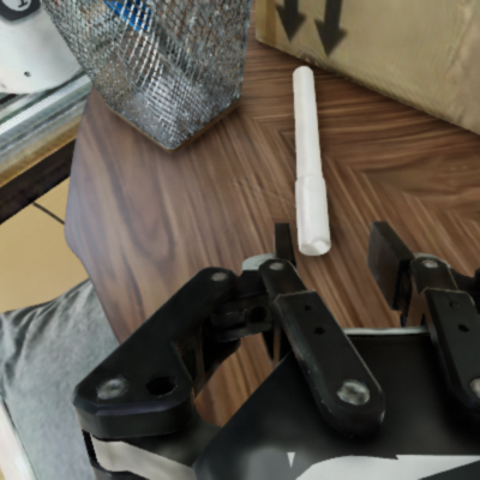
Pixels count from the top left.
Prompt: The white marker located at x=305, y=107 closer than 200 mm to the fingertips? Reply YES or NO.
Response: YES.

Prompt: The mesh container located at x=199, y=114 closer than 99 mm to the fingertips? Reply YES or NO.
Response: NO.

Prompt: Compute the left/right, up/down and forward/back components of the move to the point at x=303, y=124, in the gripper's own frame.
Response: 4 mm to the left, 38 mm up, 95 mm forward.

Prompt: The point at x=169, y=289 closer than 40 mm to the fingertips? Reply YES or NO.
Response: NO.

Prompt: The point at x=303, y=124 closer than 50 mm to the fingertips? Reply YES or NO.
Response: NO.

